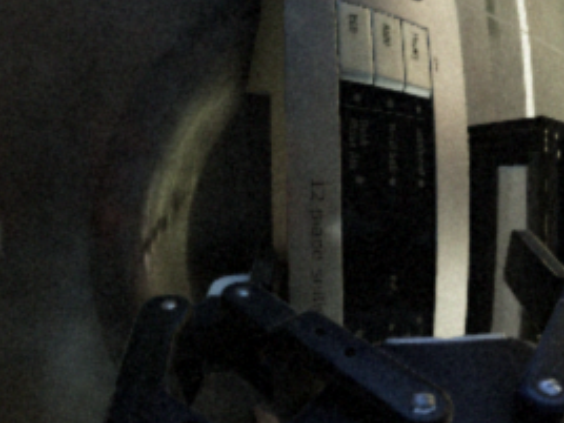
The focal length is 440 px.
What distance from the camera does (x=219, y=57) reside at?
0.144 meters

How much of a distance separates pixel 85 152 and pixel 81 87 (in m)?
0.021

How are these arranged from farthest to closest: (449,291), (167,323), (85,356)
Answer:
(449,291) → (85,356) → (167,323)

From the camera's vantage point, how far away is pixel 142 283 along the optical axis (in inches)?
5.40

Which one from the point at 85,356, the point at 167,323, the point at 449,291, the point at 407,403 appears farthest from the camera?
the point at 449,291

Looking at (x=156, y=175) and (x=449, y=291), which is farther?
(x=449, y=291)

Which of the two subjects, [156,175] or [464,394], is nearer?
[464,394]

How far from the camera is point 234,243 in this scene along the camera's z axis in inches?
6.42

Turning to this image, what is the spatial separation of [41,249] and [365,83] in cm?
11.9

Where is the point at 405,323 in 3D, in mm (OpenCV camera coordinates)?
(46, 41, 156)

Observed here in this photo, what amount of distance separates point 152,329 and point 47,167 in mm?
64

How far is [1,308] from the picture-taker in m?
0.117

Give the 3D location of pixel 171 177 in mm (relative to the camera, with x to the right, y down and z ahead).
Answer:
(-37, -12, 144)

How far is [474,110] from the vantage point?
1130mm

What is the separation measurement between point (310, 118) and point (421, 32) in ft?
0.222

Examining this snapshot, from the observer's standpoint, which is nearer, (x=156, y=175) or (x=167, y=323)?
(x=167, y=323)

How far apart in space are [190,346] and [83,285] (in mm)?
45

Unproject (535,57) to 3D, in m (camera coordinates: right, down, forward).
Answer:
(0.852, -0.551, 1.279)

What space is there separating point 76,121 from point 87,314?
0.060m

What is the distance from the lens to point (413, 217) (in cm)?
15.7

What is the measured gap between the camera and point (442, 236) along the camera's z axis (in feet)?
0.537

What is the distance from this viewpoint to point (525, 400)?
65 mm

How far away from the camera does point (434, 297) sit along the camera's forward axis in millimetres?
162
